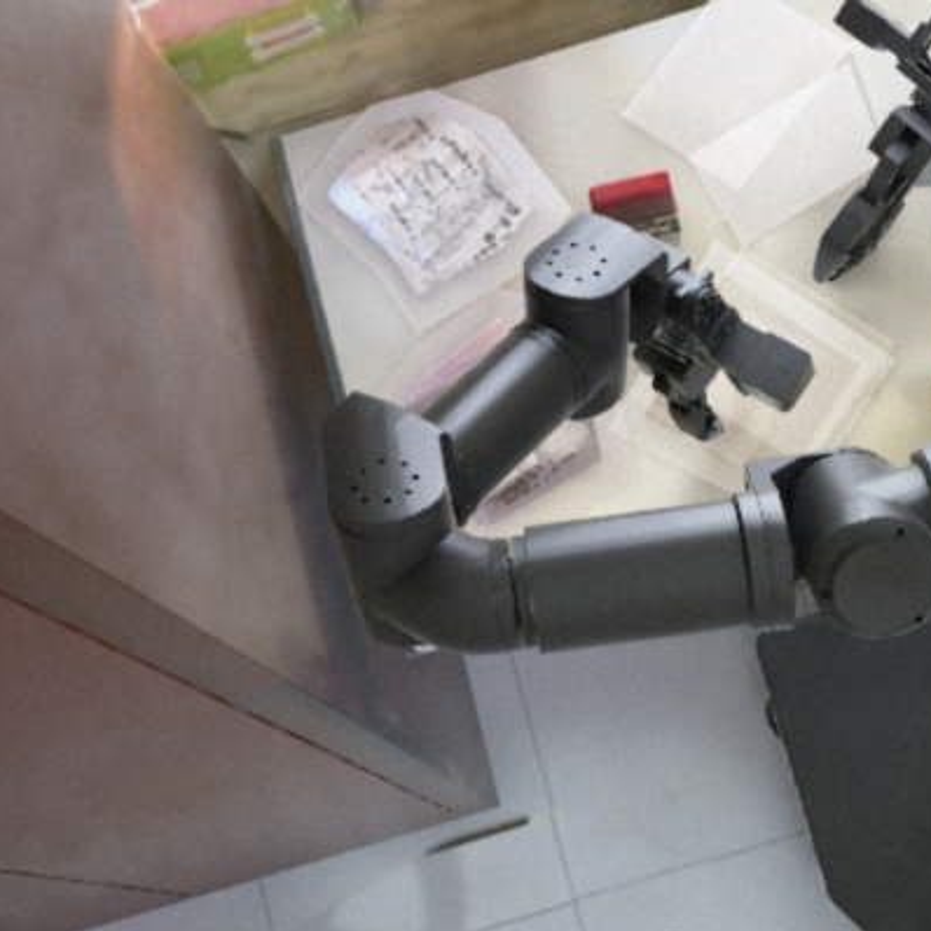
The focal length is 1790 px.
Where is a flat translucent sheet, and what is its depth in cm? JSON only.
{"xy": [836, 129], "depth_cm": 169.6}
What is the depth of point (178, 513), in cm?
121.9
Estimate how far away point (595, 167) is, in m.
1.709
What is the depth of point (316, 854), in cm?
236.2
